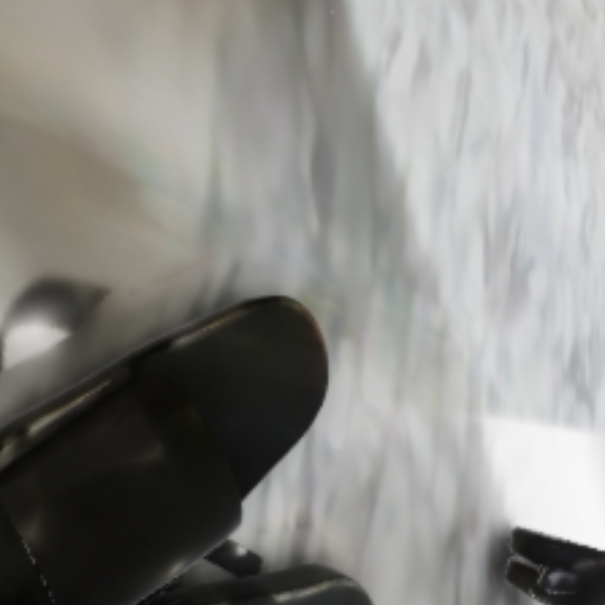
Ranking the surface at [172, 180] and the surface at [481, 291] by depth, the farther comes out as the surface at [481, 291].
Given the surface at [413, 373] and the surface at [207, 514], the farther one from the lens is the surface at [413, 373].
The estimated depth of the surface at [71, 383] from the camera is 20 cm.
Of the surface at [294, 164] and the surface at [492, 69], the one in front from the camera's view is the surface at [294, 164].
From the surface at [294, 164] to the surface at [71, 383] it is 19 cm.
